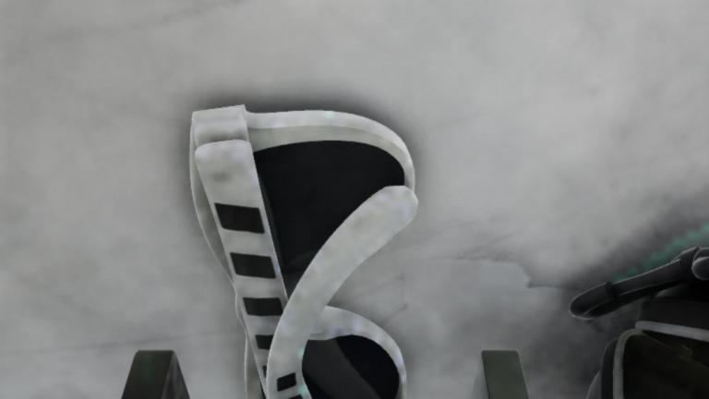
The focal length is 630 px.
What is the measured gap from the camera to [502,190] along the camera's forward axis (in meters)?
0.14

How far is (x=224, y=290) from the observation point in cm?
15.2

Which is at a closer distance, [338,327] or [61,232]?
[61,232]

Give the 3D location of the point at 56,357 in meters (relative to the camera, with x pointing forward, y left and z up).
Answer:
(0.161, 0.076, -0.040)

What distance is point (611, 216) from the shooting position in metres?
0.15

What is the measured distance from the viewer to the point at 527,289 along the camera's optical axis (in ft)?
0.54

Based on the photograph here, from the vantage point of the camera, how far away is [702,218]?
15.4cm

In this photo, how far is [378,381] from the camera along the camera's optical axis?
175mm

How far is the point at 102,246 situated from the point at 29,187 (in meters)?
0.02

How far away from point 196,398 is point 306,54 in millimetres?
112

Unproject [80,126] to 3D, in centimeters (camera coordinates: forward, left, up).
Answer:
(11.8, 5.1, 1.4)

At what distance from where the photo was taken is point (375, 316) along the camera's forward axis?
165 mm

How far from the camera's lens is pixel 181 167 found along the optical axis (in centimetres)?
12.7

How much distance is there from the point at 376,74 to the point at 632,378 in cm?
11.5

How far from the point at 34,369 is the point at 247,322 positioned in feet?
0.24

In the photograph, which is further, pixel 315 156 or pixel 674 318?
pixel 674 318

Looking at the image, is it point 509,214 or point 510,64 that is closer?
point 510,64

